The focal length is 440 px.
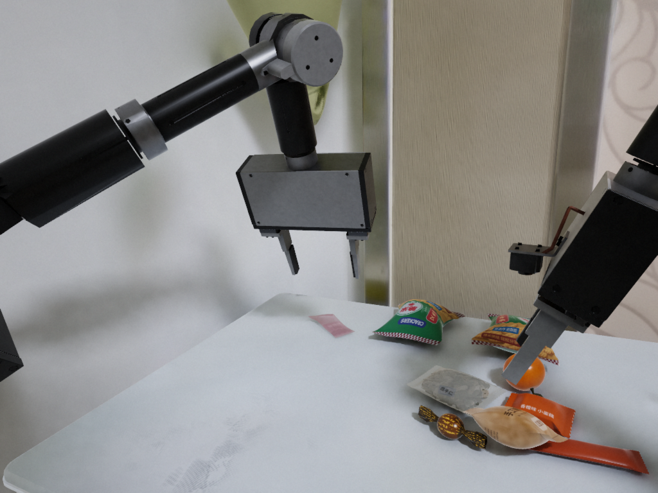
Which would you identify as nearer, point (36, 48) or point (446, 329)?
point (36, 48)

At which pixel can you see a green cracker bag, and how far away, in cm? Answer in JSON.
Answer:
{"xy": [421, 318], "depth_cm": 65.9}

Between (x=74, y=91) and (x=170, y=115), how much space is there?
0.967 ft

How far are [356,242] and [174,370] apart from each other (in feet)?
0.992

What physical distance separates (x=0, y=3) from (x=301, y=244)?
26.81 inches

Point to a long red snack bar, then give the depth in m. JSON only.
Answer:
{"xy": [601, 452], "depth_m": 0.409}

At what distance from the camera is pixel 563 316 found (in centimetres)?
31.8

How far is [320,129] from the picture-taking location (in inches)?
37.31

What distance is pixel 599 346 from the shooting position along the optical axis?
633mm

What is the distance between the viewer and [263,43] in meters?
0.383

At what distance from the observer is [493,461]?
16.47 inches

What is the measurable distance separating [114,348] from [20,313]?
0.147m

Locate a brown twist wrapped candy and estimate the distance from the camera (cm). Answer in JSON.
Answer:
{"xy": [447, 428], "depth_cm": 44.0}

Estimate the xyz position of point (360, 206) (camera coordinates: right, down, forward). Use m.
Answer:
(0.035, -0.046, 0.502)

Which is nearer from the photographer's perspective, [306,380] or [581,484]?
[581,484]

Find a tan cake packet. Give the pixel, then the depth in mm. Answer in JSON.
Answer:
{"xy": [512, 429], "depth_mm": 396}

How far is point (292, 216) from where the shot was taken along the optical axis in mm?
537

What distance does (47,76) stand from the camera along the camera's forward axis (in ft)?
1.740

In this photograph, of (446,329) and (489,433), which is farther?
(446,329)

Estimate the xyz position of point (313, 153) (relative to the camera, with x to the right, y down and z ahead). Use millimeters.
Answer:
(-18, -104, 493)

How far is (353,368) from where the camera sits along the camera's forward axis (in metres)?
0.592
